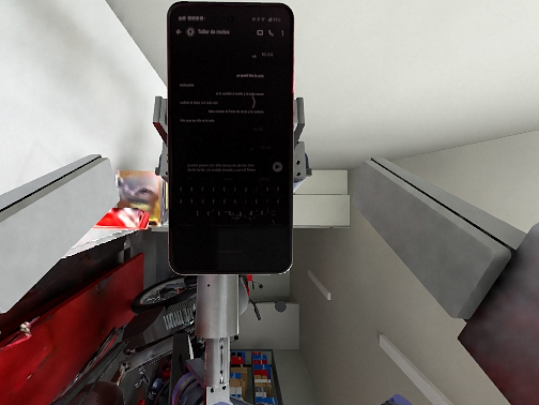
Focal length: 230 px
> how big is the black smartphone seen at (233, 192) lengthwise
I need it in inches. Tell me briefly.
Lengthwise, the black smartphone seen at (233, 192) comes in at around 6.6 inches.
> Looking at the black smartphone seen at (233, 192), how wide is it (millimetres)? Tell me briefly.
The black smartphone seen at (233, 192) is roughly 78 millimetres across.
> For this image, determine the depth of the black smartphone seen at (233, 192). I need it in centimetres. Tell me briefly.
The black smartphone seen at (233, 192) has a depth from the camera of 14.3 centimetres.
